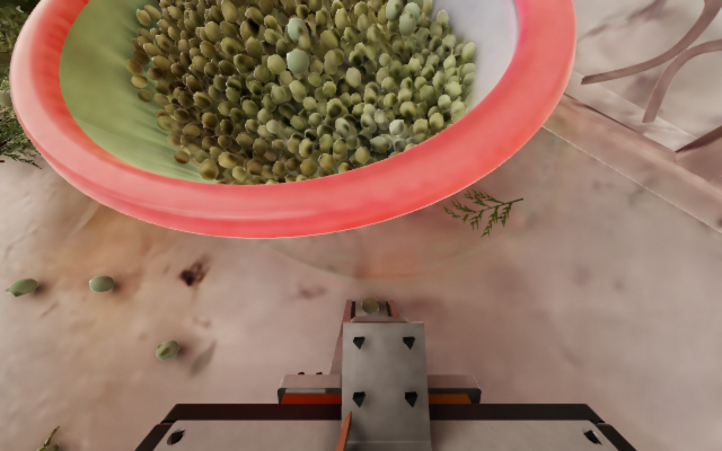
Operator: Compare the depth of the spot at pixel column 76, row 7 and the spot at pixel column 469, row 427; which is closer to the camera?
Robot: The spot at pixel column 469, row 427
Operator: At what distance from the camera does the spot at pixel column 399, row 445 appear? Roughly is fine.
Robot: Roughly 0.06 meters
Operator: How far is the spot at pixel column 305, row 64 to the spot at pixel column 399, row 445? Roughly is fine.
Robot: Roughly 0.20 meters
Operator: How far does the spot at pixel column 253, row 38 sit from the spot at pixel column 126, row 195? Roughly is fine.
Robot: Roughly 0.14 meters
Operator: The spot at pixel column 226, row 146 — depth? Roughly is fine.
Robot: Roughly 0.16 meters
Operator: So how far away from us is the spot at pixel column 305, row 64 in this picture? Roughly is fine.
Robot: Roughly 0.15 meters
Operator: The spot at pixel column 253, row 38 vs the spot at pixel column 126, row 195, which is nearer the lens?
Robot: The spot at pixel column 126, row 195
